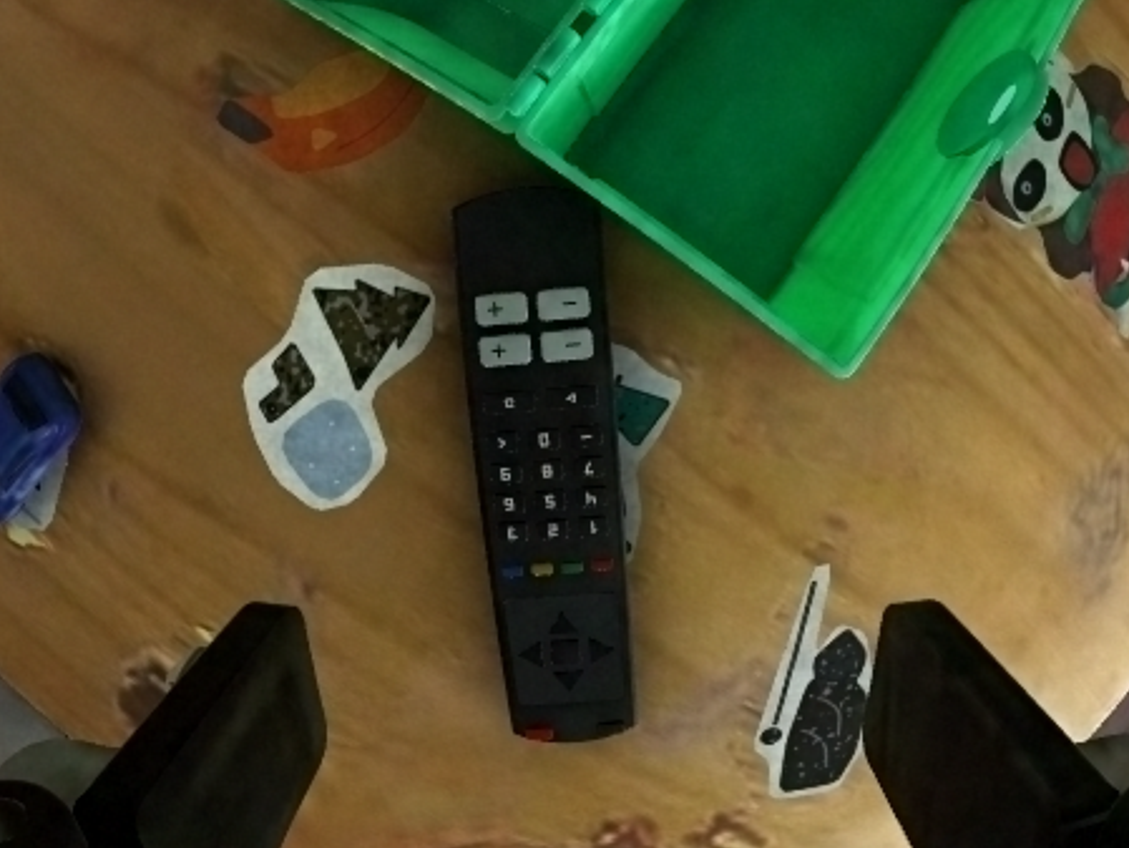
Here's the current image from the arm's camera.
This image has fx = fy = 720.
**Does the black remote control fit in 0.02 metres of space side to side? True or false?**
False

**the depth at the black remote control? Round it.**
Approx. 0.18 metres

